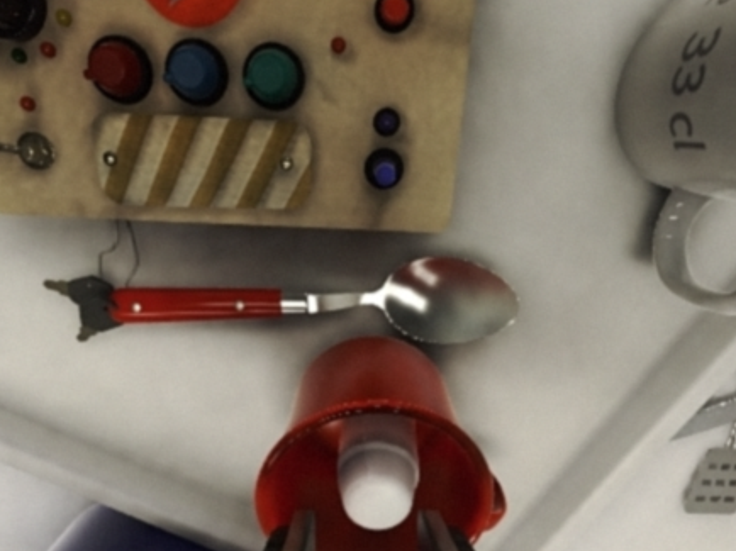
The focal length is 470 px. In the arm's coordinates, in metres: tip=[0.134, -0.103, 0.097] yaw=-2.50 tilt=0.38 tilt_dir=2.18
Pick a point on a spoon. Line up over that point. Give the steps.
Spoon: at (479, 294)
Spot straight below the gripper: (364, 481)
Offset right in the picture ≈ 0.052 m
Offset up in the picture ≈ 0.062 m
Picture right, in the arm's axes = (cos(yaw), sin(yaw)) = (cos(-2.50), sin(-2.50)) = (-0.801, -0.598)
Picture up, in the arm's axes = (-sin(yaw), cos(yaw)) = (0.598, -0.801)
Move = offset right × picture right + offset up × picture up = 0.052 × (-0.801, -0.598) + 0.062 × (0.598, -0.801) = (-0.005, -0.081) m
Goal = tip + move = (0.134, -0.103) + (-0.005, -0.081) = (0.129, -0.184) m
Length of the move = √((-0.005)² + (-0.081)²) = 0.081 m
Lined up to begin with (within 0.02 m)? 0.081 ≥ 0.02, so no
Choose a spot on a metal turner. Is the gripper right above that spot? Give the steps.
Metal turner: at (726, 490)
Spot straight below the gripper: (364, 481)
Offset right in the picture ≈ 0.211 m
Offset up in the picture ≈ -0.063 m
Picture right, in the arm's axes = (cos(yaw), sin(yaw)) = (cos(-2.50), sin(-2.50)) = (-0.801, -0.598)
Picture up, in the arm's axes = (-sin(yaw), cos(yaw)) = (0.598, -0.801)
Move = offset right × picture right + offset up × picture up = 0.211 × (-0.801, -0.598) + (-0.063) × (0.598, -0.801) = (-0.207, -0.076) m
Goal = tip + move = (0.134, -0.103) + (-0.207, -0.076) = (-0.073, -0.179) m
Length of the move = √((-0.207)² + (-0.076)²) = 0.221 m
Lined up (within 0.02 m)? 0.221 ≥ 0.02, so no
